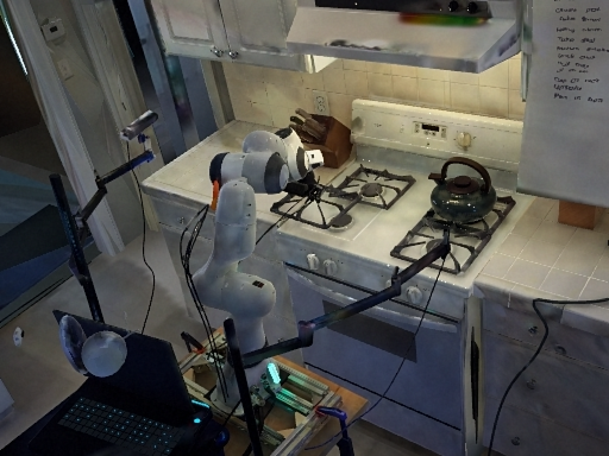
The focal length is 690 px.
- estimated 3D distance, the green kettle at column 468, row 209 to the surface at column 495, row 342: 0.44 meters
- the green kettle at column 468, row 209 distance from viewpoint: 2.25 meters
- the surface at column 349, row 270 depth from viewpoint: 2.34 meters
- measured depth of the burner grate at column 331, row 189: 2.55 meters
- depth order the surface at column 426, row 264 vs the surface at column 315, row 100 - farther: The surface at column 315, row 100
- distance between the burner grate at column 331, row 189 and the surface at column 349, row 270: 0.36 meters
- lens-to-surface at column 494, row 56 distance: 1.87 meters
